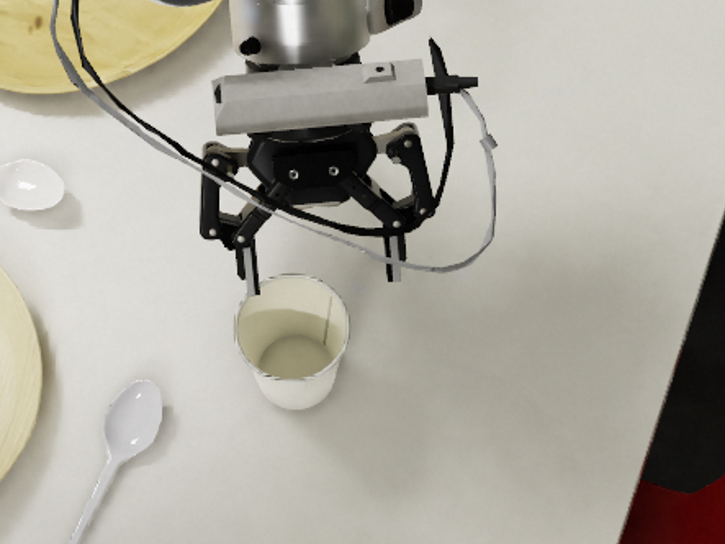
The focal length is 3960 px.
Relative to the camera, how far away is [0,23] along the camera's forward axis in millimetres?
2796

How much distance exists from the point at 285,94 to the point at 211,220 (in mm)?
145

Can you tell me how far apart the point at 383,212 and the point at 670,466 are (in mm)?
957

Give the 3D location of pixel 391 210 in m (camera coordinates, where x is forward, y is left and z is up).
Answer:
(2.563, -0.019, 0.040)

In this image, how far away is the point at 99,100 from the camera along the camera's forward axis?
241.9cm

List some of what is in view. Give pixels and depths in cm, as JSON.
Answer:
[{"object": "white spoon", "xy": [27, 190], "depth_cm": 274.9}, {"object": "white cup", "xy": [285, 340], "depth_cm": 270.1}]

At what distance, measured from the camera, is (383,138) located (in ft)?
8.383

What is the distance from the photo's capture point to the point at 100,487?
8.740ft

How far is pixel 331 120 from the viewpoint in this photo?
244.8cm

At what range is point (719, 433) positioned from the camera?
11.390 feet

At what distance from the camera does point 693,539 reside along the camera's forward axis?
2932mm

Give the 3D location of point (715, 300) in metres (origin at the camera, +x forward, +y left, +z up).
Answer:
(3.518, -0.314, -0.025)

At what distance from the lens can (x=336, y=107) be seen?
244.5 cm
